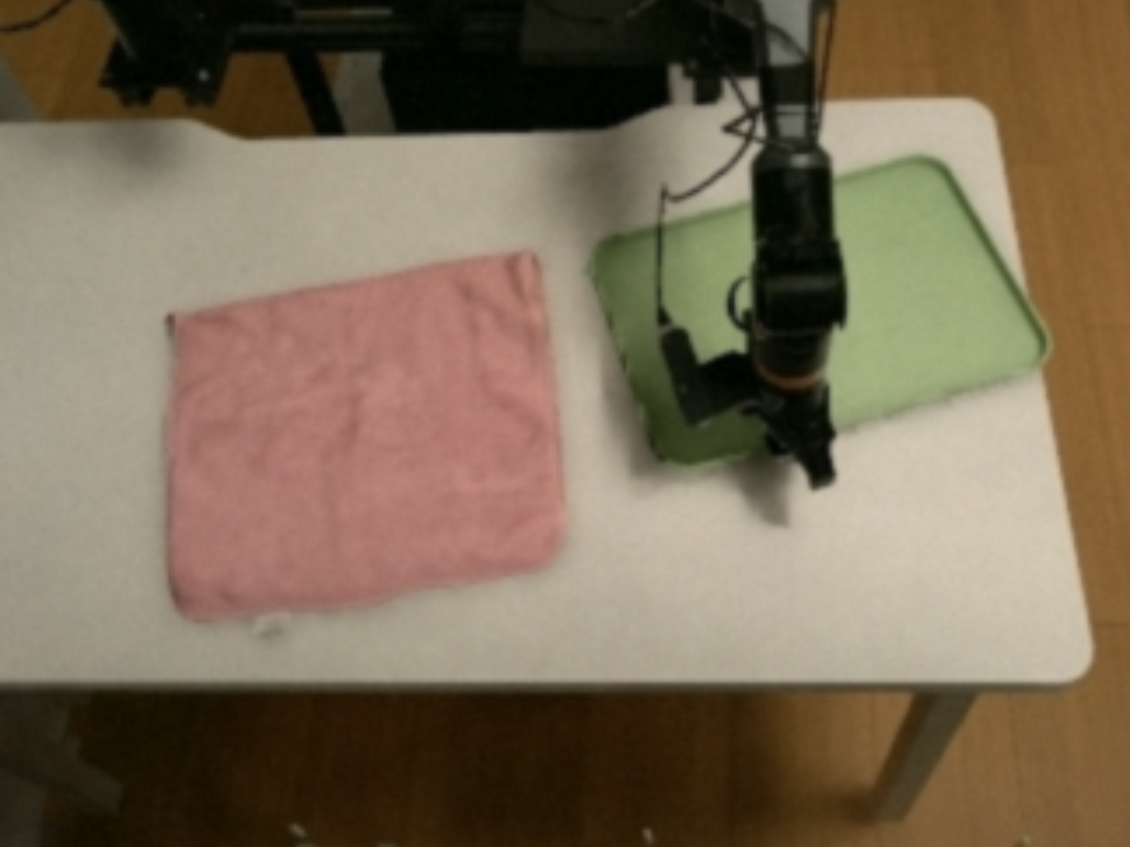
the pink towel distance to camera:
1.112m
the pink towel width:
0.344m
